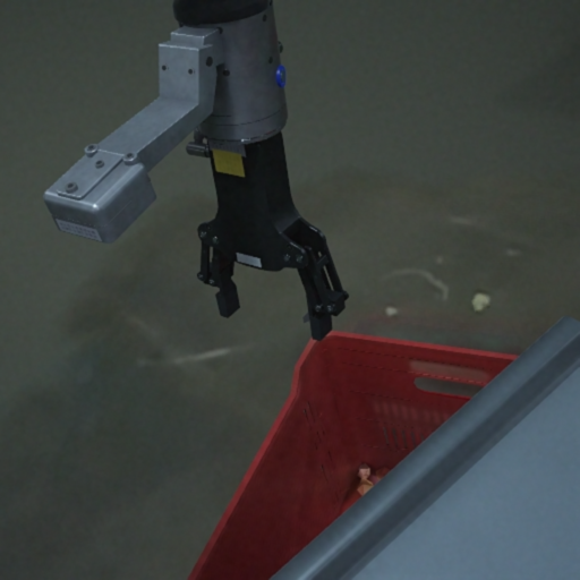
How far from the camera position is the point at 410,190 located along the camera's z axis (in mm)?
2239

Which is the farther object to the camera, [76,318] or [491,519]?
[76,318]

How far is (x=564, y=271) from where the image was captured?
1933 mm

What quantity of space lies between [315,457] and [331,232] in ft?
2.556

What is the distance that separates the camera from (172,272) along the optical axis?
220.0 cm

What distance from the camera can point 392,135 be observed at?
2.426m

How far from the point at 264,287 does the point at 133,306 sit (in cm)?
28.3

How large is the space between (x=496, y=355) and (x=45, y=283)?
1.232 meters

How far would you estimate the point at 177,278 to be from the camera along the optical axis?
2181 mm

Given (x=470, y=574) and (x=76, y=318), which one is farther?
(x=76, y=318)

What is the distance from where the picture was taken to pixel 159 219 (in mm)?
2370

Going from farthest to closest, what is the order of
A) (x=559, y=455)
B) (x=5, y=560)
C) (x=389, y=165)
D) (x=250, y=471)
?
(x=389, y=165), (x=5, y=560), (x=250, y=471), (x=559, y=455)

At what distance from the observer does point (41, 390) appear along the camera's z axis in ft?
6.560

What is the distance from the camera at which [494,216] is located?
2105 mm

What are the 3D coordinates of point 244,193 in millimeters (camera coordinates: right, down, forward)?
(-29, -62, 654)

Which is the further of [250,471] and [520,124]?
[520,124]

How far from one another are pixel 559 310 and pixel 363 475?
50.3 centimetres

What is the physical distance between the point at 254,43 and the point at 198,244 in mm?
1681

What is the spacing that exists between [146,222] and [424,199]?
2.119ft

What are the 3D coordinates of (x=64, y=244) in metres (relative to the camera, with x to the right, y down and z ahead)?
(-0.526, -0.107, 2.377)

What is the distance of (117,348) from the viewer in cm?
204.7

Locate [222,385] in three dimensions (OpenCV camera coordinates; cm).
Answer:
(-12.5, 17.8, 189.8)

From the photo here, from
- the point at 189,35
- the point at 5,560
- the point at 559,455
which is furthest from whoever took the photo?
the point at 5,560
